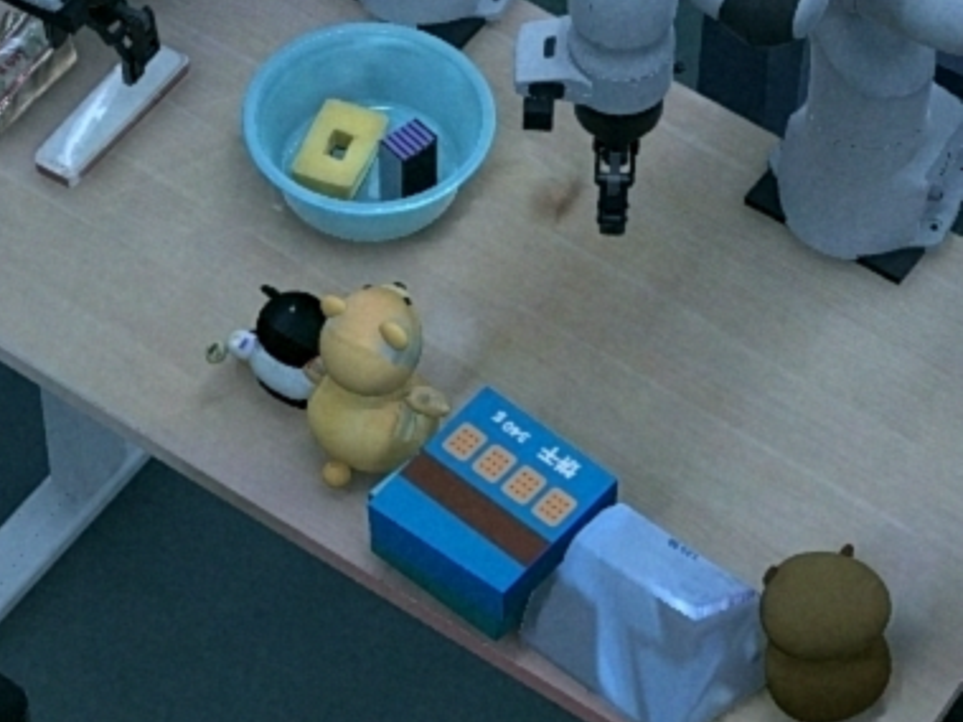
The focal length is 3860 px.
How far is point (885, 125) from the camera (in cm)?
347.7
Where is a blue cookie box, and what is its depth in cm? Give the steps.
Location: (463, 491)
Edges: (426, 574), (554, 434)
Apparent size = √((554 − 426)² + (574 − 434)²) = 190 px
True size ≈ 16.5 cm
Depth = focal length × true size ÷ apparent size = 3860 × 16.5 ÷ 190 = 335.2 cm
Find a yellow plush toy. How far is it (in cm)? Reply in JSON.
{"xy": [364, 362], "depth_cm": 332.7}
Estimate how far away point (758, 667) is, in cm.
328.0
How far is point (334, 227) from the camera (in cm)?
361.1
